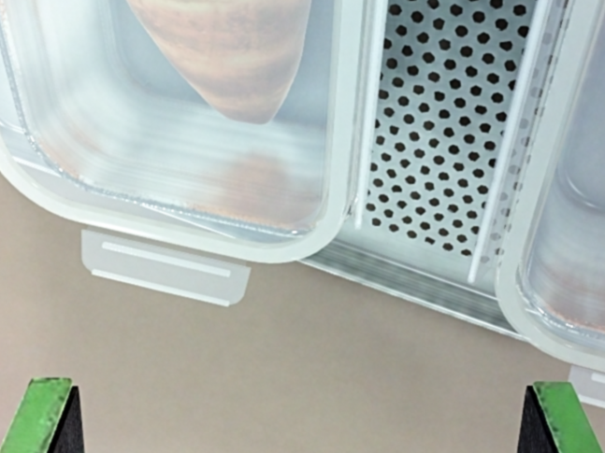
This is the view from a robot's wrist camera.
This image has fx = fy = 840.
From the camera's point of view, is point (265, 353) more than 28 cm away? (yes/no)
Yes.
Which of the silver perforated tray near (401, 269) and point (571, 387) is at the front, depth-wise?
Point (571, 387) is in front.
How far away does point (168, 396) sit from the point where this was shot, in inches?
It's roughly 19.7 in from the lens.
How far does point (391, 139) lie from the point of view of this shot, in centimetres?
The depth is 33.0 cm.
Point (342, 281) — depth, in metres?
That's 0.393 m.
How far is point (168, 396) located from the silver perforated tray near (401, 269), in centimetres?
They're about 19.8 cm apart.
